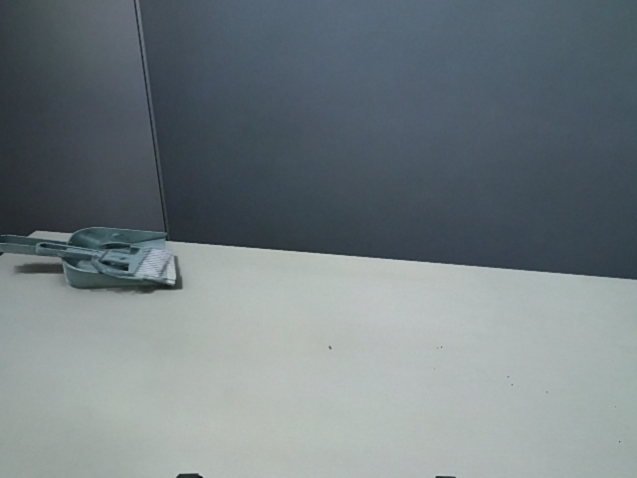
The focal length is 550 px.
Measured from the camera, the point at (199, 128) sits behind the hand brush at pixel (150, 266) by 38.9 cm.
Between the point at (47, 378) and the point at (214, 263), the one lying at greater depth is the point at (214, 263).
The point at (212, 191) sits 105.0 cm from the camera.
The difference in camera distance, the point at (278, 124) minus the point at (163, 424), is 55.0 cm.
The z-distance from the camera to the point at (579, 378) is 49.6 cm.
